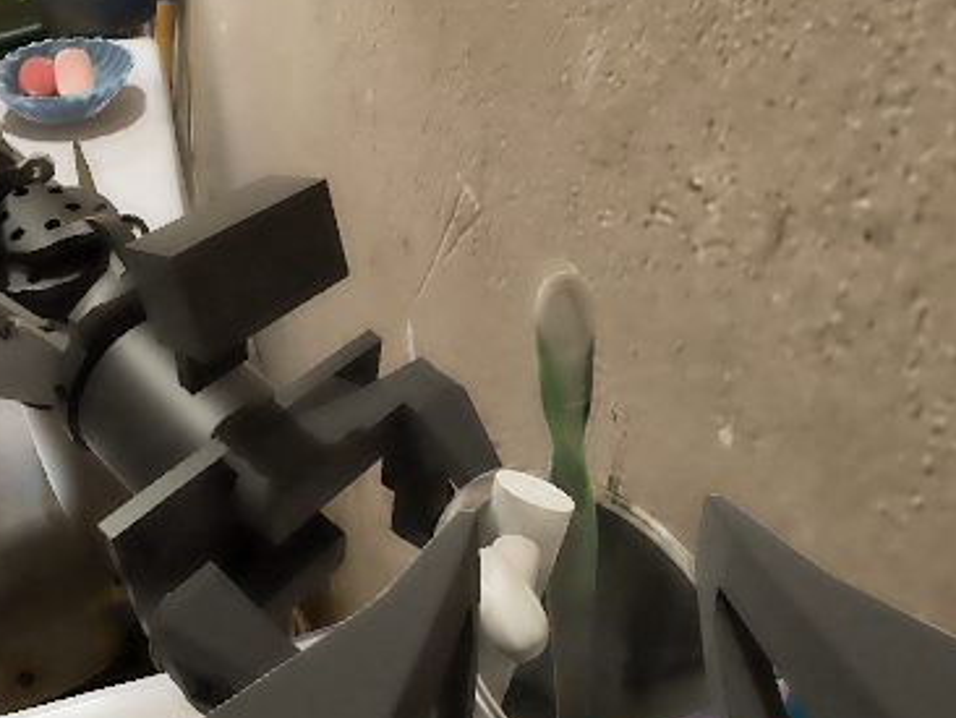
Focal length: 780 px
The left-right offset of the green toothbrush at x=565, y=332 with respect to the end effector is 0.3 cm left.
In this image, point x=32, y=351 sits on the gripper's left.
In the pointing direction, the distance still to close between the jaws and the green toothbrush at x=565, y=332 is 4.3 cm.
Along the gripper's pointing direction, point x=32, y=351 lies ahead of the fingertips by 10.3 cm.
